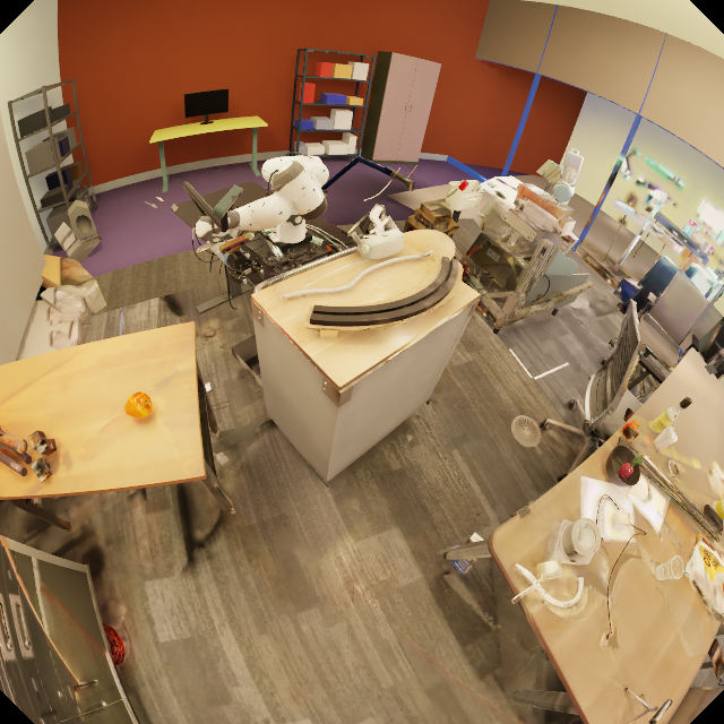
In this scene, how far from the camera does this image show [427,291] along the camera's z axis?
105.1cm

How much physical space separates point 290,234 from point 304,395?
0.744 meters

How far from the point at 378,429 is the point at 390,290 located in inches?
23.87

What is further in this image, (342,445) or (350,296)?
(342,445)

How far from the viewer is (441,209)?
6.344 feet

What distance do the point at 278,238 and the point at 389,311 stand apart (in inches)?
28.70

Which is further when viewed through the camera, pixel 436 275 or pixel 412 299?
pixel 436 275

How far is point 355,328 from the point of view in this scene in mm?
926

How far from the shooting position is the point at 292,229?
1.365 meters

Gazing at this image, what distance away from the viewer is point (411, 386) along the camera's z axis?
1.334m

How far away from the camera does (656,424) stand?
3.700ft

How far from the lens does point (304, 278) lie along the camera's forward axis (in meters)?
1.119

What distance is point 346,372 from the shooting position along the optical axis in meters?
0.890

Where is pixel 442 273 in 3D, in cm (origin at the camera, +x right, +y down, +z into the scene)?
(28.5, -31.3, 113.5)

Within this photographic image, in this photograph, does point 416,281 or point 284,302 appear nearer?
point 284,302

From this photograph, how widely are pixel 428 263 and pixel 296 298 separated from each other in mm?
572

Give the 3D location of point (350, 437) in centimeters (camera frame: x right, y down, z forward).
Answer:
(-4.3, 27.4, 120.3)
